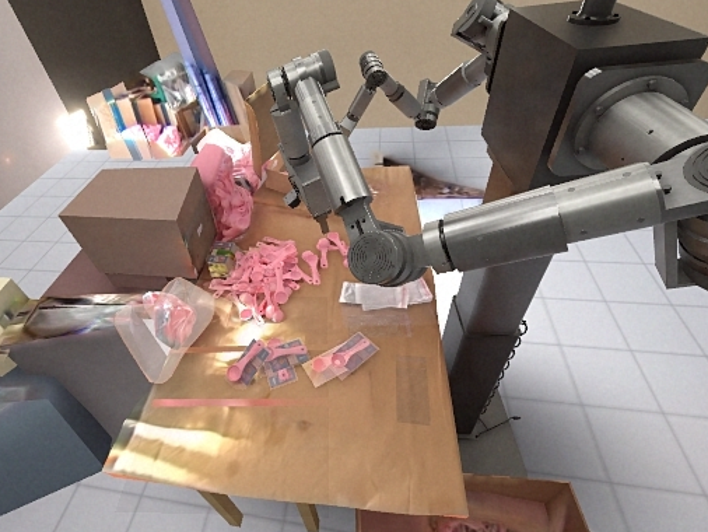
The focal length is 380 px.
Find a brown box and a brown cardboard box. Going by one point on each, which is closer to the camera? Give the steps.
Brown box: at (111, 214), depth ≈ 94.8 cm
Brown cardboard box: at (560, 513), depth ≈ 113.1 cm
Compare the depths: 94.8 < 113.1
Closer to the camera: brown box
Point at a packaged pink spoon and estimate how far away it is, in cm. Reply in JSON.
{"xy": [323, 373], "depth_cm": 87.2}
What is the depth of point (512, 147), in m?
0.734
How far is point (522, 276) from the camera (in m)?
0.923
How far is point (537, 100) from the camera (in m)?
0.636
